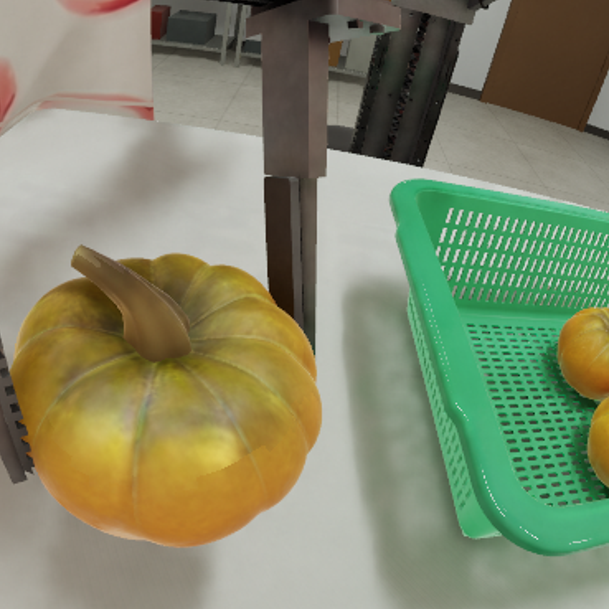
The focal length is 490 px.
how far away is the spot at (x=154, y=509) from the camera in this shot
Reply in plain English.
From where the picture was taken, the spot at (x=154, y=509) is about 0.084 meters away.
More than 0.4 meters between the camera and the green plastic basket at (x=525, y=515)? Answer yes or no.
No.
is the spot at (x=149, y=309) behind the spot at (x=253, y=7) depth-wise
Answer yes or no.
No.
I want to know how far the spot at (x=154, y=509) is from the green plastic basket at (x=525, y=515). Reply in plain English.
From the spot at (x=154, y=509) to the green plastic basket at (x=525, y=515) it is 0.135 meters.
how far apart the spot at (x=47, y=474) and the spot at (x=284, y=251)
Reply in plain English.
The estimated distance from the spot at (x=284, y=251) to the spot at (x=47, y=474) is 0.079 meters.
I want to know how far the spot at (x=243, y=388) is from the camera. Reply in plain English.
The depth of the spot at (x=243, y=388) is 0.097 meters.
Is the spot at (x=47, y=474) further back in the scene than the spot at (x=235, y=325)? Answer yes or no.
No.
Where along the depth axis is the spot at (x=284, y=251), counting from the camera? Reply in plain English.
The distance from the camera to the spot at (x=284, y=251) is 0.126 meters.
